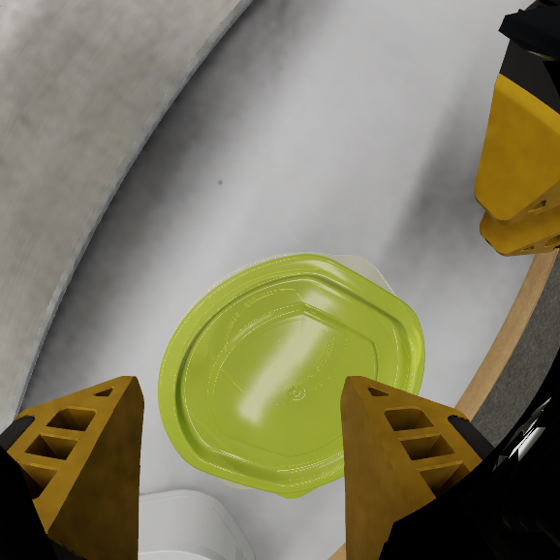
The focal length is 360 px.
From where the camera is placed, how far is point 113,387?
0.288 ft

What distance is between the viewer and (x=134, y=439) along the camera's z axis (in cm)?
9.0

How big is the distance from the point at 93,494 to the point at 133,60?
0.188 metres

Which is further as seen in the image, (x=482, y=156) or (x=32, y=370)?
(x=32, y=370)

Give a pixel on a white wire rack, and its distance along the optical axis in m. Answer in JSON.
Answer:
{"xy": [42, 57], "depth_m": 0.142}

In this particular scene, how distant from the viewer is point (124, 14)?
0.145 meters

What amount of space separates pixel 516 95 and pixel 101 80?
0.182m

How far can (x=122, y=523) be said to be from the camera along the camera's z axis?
0.230 ft

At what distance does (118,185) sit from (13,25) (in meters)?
0.136

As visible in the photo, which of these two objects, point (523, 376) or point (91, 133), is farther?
point (523, 376)

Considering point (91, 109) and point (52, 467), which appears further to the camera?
point (91, 109)

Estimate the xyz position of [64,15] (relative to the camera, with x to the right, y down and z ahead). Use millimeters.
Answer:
(-120, -155, 139)

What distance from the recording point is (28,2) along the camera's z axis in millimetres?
133

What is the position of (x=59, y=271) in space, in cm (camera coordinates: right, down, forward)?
(-11.4, -0.5, 16.0)

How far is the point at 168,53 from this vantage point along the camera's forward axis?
152mm

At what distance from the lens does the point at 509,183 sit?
0.278ft

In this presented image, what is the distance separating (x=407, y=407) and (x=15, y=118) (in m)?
0.224

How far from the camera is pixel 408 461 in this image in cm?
6.3
